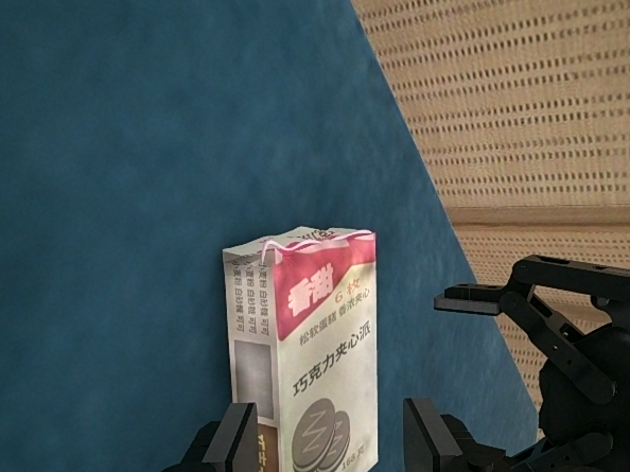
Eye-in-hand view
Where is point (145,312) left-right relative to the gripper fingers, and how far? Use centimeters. Maybe 8.2 cm left.
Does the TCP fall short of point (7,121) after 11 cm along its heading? Nope
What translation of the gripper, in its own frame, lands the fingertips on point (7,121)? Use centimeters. Move the gripper 11.4 cm left, 9.4 cm up and 5.4 cm forward.
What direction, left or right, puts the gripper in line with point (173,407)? My answer: left.
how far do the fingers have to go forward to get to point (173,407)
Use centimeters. 10.8 cm or so.
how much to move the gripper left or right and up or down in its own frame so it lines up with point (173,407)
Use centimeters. Aligning the claw with point (173,407) in the end effector's frame takes 7.4 cm left and 3.3 cm down.
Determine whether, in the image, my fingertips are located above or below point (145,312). The fingertips appear below point (145,312) in the image.
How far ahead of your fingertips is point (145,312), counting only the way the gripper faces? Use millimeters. Approx. 98 mm.
